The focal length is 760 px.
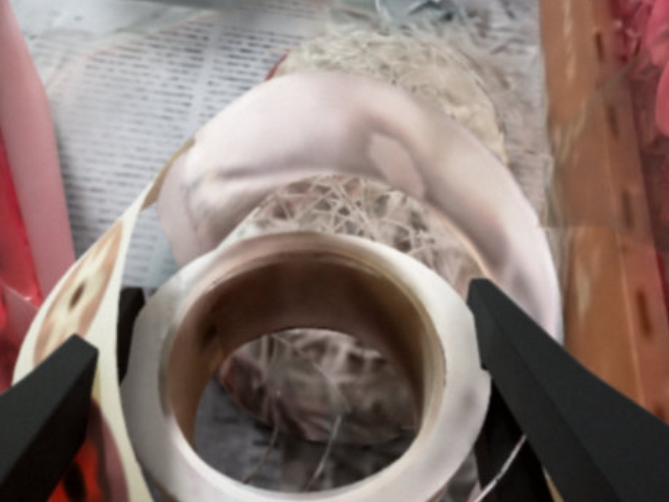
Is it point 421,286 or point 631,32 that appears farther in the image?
point 631,32

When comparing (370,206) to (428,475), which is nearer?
(428,475)

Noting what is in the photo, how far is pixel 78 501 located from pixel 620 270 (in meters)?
0.195

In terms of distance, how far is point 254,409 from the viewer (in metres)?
0.269

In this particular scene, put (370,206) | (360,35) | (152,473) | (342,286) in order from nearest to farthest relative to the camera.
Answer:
(152,473), (342,286), (370,206), (360,35)

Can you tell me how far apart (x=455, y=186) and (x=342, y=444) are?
144mm

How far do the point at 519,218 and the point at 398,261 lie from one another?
0.026m

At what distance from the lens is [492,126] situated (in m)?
0.323

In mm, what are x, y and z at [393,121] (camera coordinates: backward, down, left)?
(-154, -26, -12)

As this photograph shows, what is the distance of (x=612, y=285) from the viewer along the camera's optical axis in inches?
9.90

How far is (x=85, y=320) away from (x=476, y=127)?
0.765 ft

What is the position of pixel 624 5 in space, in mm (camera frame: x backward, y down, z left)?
(-345, -112, -132)

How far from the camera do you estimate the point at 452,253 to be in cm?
27.6

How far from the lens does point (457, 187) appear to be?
154mm

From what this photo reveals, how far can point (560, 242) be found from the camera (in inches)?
12.15

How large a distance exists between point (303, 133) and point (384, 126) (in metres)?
0.018

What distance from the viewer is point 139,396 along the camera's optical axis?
11.5cm

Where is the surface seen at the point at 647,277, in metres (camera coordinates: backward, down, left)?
(-0.245, 0.008, -0.100)

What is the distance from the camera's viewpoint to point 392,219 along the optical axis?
0.899 feet

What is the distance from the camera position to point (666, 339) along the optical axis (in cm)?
23.4

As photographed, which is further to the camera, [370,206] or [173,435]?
[370,206]

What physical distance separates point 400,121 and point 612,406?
0.267 ft

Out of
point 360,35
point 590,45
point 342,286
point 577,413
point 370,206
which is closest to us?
point 577,413
